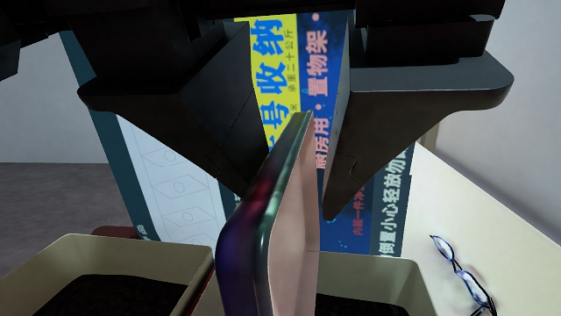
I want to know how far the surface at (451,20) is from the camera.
5.7 cm
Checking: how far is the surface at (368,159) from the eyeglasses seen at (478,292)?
38.2 cm
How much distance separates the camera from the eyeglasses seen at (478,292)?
34.1 cm
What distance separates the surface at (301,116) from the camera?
14.9 cm
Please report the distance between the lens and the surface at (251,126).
9.9 cm
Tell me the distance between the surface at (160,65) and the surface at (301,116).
9.1 cm
